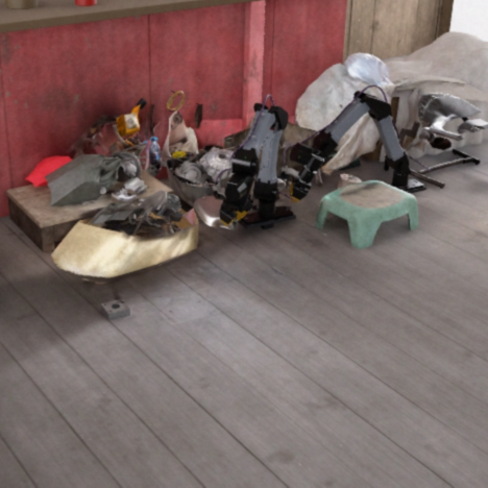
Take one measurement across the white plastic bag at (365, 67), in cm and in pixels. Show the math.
Physical size ≈ 19.4 cm
Edges: (345, 60), (388, 75)
Apparent size = √((388 − 345)² + (75 − 60)²) = 46 px
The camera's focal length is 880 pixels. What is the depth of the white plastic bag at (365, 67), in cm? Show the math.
Distance = focal length × physical size ÷ apparent size = 880 × 19.4 ÷ 46 = 371.1 cm
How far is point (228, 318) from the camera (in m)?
2.696
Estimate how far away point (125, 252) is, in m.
2.921
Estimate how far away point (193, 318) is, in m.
2.694
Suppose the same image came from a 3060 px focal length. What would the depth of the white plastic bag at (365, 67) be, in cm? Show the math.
Distance = focal length × physical size ÷ apparent size = 3060 × 19.4 ÷ 46 = 1290.5 cm
